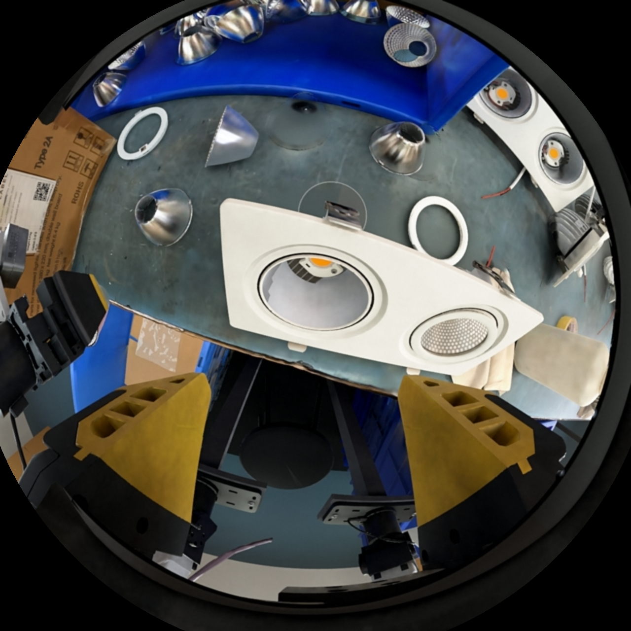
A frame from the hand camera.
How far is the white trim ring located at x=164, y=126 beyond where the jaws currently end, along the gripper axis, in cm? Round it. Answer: 23 cm more.
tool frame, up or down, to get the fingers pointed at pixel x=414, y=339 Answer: To aim directly at pixel x=414, y=339, the end effector must shift, in its own frame, down.
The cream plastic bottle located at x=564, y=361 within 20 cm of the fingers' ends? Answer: No.
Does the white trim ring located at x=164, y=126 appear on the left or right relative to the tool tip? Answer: That's left.
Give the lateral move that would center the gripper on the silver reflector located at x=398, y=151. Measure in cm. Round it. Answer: For the silver reflector located at x=398, y=151: 10 cm to the right.
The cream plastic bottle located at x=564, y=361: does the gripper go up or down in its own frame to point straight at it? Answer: To aim directly at the cream plastic bottle located at x=564, y=361, the end effector must shift, in its own frame, down.
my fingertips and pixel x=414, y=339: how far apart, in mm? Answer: Distance is 156 mm.
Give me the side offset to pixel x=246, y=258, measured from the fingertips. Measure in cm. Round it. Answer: About 4 cm to the left.
